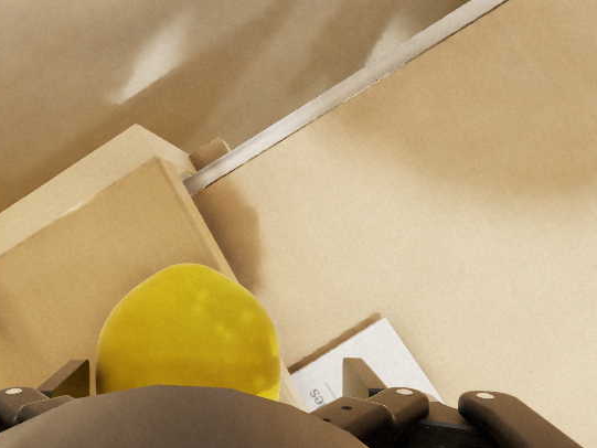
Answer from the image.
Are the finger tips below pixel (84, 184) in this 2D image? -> yes
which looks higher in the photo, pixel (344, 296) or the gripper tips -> pixel (344, 296)
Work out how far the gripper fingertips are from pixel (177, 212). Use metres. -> ~0.071 meters
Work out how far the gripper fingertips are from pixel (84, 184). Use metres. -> ~0.100 meters
